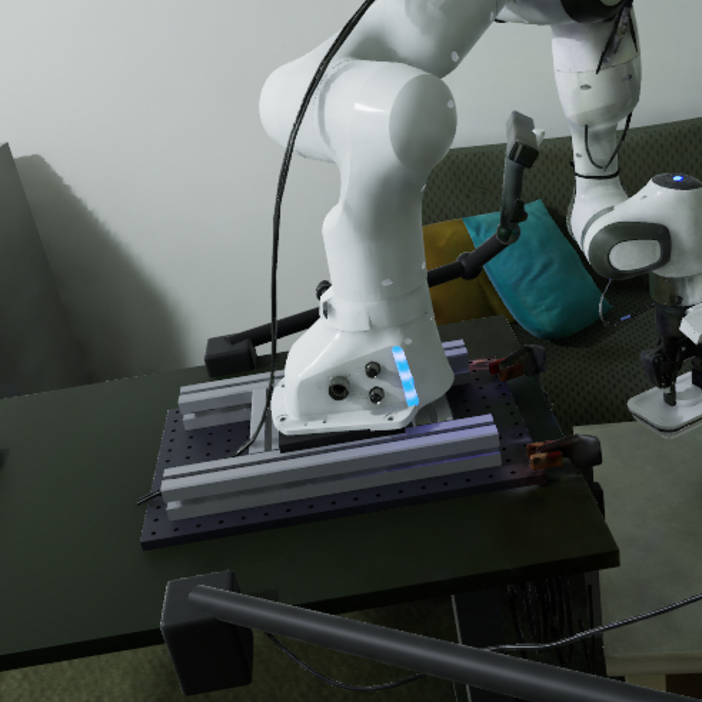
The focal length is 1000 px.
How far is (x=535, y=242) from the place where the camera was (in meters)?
2.03

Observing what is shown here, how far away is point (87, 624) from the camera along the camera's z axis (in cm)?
101.2

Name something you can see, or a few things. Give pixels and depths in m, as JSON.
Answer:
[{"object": "white lid", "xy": [691, 396], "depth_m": 1.511}]

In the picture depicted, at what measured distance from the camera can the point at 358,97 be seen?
3.203 feet

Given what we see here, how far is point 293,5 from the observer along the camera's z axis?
7.587 ft

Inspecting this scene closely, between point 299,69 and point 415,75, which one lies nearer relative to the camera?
point 415,75

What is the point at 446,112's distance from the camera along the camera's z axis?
0.97 metres

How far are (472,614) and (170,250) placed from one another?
159.3cm

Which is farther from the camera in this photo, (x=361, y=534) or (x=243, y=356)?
(x=243, y=356)

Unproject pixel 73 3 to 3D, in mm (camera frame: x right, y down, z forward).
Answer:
(-653, -818, 2375)

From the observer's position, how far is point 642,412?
1.51 meters

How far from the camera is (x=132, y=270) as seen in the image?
105.65 inches

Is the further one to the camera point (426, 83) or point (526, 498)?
point (526, 498)

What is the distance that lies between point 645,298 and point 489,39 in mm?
692

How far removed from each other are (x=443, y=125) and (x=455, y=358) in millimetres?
394

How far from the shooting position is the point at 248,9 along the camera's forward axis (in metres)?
2.33

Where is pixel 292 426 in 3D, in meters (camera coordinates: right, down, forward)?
(-0.067, 0.087, 1.152)

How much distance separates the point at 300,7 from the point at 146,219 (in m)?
0.68
